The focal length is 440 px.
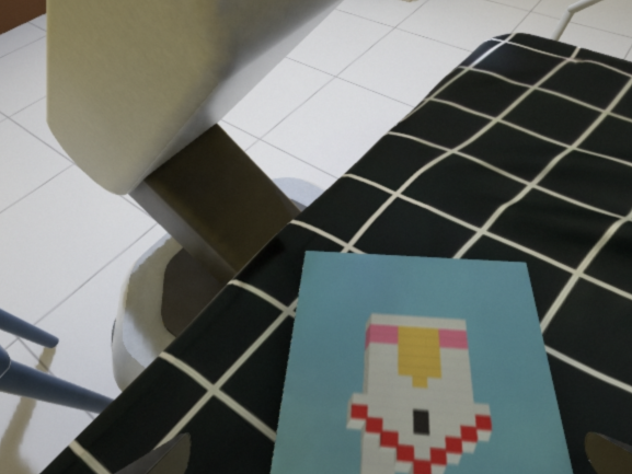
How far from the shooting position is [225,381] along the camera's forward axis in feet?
0.570

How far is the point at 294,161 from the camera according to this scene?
130.3 centimetres

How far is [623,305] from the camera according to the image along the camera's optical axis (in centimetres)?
17.9

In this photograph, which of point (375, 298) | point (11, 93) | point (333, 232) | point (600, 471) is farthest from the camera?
point (11, 93)

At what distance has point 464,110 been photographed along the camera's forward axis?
0.854ft

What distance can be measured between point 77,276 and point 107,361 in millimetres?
264

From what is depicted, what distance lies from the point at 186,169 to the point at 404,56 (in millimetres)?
1293

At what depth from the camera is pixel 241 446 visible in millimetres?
160

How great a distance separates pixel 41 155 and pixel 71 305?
606 millimetres

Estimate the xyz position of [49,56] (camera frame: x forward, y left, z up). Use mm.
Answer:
(395, 240, 164)

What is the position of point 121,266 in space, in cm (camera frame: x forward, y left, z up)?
(112.0, 49.0, -7.3)

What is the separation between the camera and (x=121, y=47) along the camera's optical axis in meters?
0.300

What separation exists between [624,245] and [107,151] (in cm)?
48.1

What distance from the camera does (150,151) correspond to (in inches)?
16.13

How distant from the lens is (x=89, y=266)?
1.127 metres

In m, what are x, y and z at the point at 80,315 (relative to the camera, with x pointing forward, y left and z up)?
(1.045, 0.548, -0.182)

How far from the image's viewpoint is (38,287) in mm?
1100

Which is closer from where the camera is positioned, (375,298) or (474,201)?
(375,298)

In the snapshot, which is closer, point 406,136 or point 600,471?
point 600,471

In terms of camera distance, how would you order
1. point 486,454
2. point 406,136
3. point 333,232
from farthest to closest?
point 406,136 > point 333,232 > point 486,454

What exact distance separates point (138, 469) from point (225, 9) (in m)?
0.214

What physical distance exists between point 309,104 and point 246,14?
1.270m

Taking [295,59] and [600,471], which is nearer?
[600,471]
